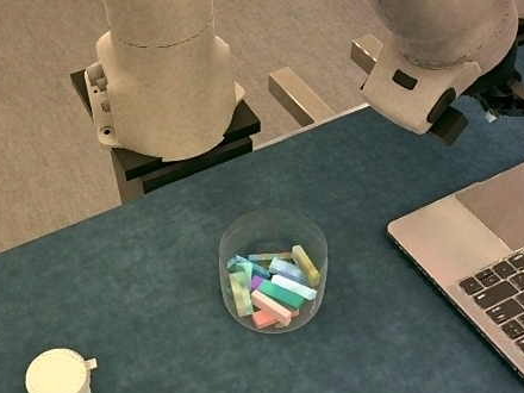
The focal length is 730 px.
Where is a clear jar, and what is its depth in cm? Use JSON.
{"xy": [285, 232], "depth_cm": 71.3}
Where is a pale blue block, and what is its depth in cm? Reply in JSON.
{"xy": [282, 267], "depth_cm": 71.2}
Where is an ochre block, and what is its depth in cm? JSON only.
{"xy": [298, 249], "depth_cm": 70.7}
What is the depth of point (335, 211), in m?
0.773
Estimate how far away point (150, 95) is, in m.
0.782
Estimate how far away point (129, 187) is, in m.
0.934
